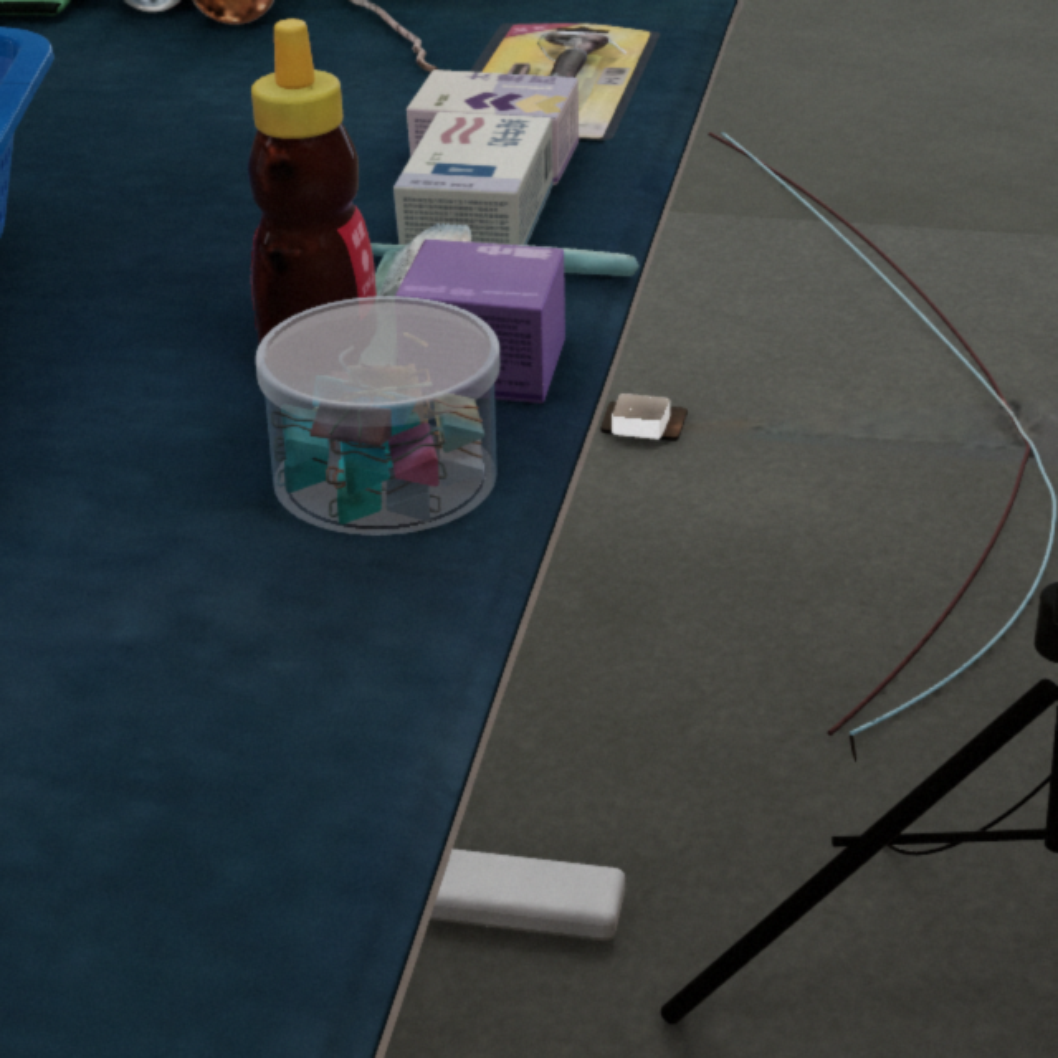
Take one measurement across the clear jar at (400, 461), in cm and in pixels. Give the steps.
Real size ≈ 9.4 cm
Opposite edges: (271, 468), (495, 456)
Apparent size = √((495 - 271)² + (468 - 456)²) = 224 px
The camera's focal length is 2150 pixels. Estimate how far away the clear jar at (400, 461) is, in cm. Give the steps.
Distance = focal length × real size / apparent size = 2150 × 9.4 / 224 = 90.2 cm
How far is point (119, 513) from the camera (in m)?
0.912
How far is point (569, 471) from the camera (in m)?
0.942
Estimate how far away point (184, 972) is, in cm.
67.6
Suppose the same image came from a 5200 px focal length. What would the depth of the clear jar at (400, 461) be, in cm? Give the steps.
Distance = focal length × real size / apparent size = 5200 × 9.4 / 224 = 218.2 cm
